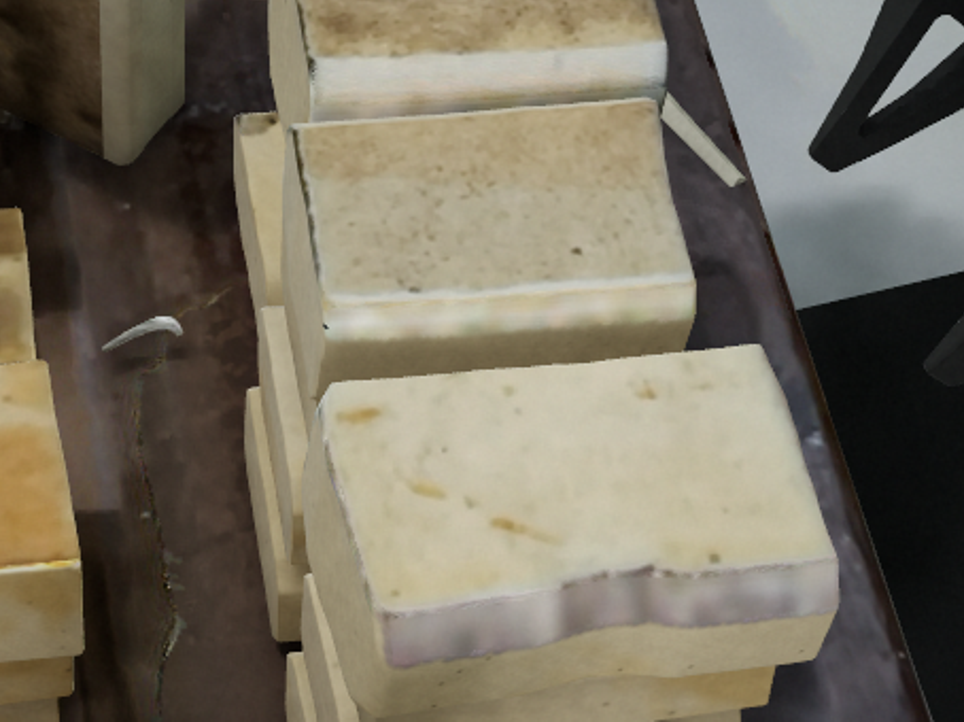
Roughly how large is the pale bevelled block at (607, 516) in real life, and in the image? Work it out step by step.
Real size ~ 16.1 cm
Endpoints: (308, 556), (814, 489)
Size in pixels = sqrt((814 - 308)**2 + (556 - 489)**2) = 510 px
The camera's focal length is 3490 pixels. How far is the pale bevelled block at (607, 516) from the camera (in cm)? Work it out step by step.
Distance = focal length * real size / size in pixels = 3490 * 16.1 / 510 = 110.2 cm
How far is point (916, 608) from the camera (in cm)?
193.6
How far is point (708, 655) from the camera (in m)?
1.085
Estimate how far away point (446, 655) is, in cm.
105.8
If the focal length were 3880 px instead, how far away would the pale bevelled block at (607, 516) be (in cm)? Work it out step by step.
Distance = focal length * real size / size in pixels = 3880 * 16.1 / 510 = 122.5 cm
